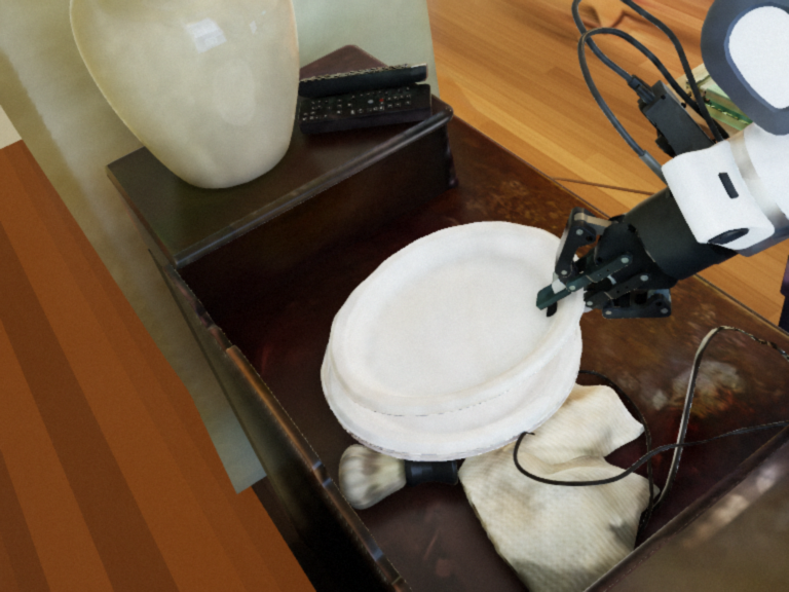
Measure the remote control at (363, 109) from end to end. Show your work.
Physical size ~ 15.9 cm
Endpoints: (298, 118), (431, 100)
Size in pixels = sqrt((431 - 298)**2 + (118 - 100)**2) = 134 px
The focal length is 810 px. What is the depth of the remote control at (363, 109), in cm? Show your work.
Depth = focal length * physical size / size in pixels = 810 * 15.9 / 134 = 96.1 cm
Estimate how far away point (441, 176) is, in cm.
102.5
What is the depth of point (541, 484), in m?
0.683
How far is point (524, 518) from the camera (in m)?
0.679
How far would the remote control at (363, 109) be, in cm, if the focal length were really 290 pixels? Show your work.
Depth = focal length * physical size / size in pixels = 290 * 15.9 / 134 = 34.4 cm
